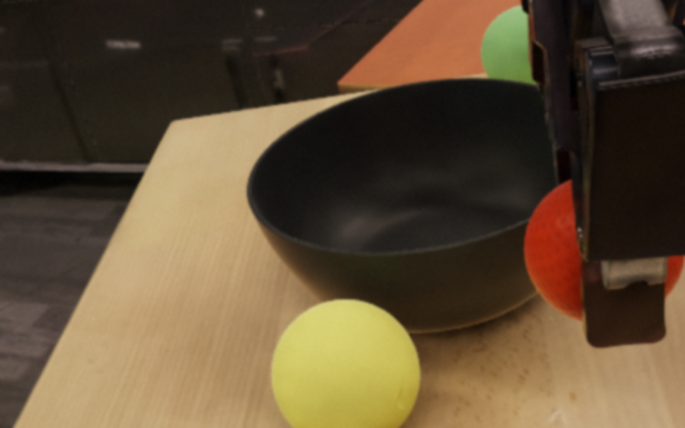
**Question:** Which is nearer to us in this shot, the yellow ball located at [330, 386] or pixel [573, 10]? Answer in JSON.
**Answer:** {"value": "pixel [573, 10]"}

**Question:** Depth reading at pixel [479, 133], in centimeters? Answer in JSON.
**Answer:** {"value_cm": 51.0}

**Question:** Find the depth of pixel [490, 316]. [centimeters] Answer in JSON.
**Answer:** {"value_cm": 41.0}

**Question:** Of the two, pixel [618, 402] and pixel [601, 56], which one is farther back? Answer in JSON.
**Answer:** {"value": "pixel [618, 402]"}

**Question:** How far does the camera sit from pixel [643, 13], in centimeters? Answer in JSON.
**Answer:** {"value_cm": 18.7}

